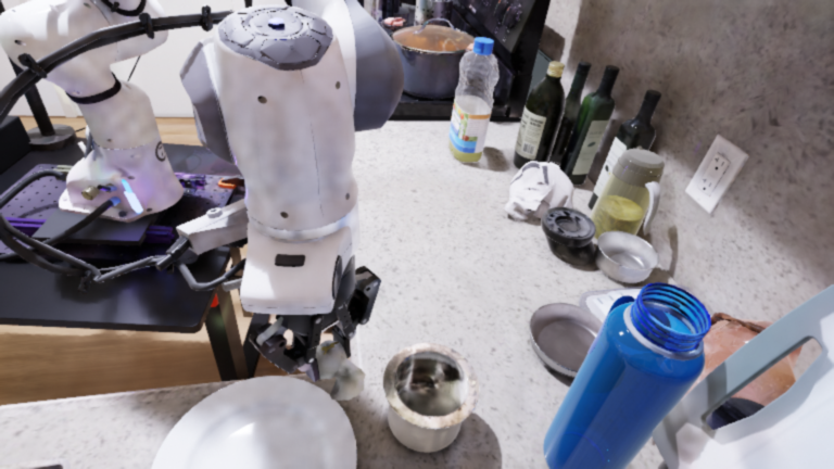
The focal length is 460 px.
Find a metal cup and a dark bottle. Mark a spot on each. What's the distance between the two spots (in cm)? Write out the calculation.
Metal cup: pixel (421, 388), depth ≈ 63.4 cm
Dark bottle: pixel (534, 147), depth ≈ 107.4 cm
Gap across the image ≈ 49.2 cm
Depth gap = 107.4 − 63.4 = 44.0 cm
Total distance = √(gap across the image² + depth gap²) = √(49.2² + 44.0²) = 66.0 cm
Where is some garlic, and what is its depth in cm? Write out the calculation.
Pixel: (331, 357)
Edges: (324, 341), (353, 397)
Span in the image = √((353 − 324)² + (397 − 341)²) = 63 px
True span ≈ 6.5 cm
Distance from the camera = focal length × true span / span in the image = 460 × 6.5 / 63 = 47.5 cm
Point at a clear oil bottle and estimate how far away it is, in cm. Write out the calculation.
Pixel: (471, 112)
Edges: (464, 162), (481, 54)
Span in the image = √((481 − 464)² + (162 − 54)²) = 109 px
True span ≈ 24.7 cm
Distance from the camera = focal length × true span / span in the image = 460 × 24.7 / 109 = 104.2 cm
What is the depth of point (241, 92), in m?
0.273
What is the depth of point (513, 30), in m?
1.220
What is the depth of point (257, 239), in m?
0.341
